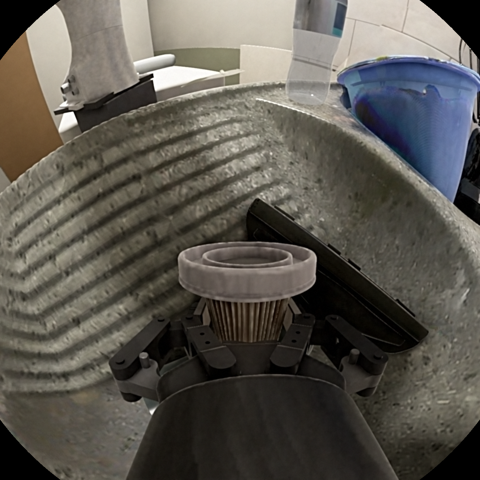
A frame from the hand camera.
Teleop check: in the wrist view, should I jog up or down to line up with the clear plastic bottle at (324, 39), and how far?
Moving 11.6 in up aligns it.
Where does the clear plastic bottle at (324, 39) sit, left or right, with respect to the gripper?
Right, judging by the image.
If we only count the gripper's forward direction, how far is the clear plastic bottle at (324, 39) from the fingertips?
The clear plastic bottle at (324, 39): 0.3 in.
